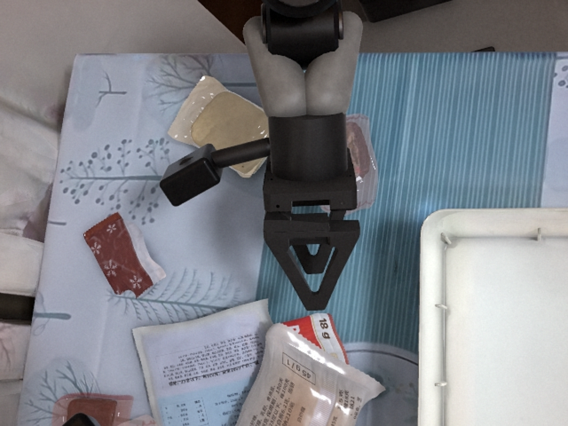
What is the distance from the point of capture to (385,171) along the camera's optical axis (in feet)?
2.274

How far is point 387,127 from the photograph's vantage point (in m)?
0.700

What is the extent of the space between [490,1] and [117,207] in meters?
0.728

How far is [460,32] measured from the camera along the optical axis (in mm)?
1212

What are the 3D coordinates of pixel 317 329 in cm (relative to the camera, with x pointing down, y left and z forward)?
(10.2, -2.9, 68.0)

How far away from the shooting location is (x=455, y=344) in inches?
25.48

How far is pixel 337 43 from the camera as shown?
1.802ft

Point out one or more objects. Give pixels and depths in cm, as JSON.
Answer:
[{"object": "reddish-brown snowflake packet", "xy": [113, 247], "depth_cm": 75.3}]

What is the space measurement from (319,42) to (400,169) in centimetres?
18.2

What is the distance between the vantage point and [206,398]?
678mm

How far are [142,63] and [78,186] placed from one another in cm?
14.0

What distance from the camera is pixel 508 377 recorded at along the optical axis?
2.070ft

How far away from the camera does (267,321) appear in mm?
673

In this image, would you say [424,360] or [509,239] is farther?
[509,239]

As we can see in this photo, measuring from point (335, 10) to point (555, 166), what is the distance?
0.241 metres

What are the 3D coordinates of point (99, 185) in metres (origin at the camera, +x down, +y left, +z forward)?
(-0.028, 0.183, 0.777)

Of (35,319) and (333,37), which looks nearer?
(333,37)

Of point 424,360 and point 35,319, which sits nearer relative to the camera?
point 424,360
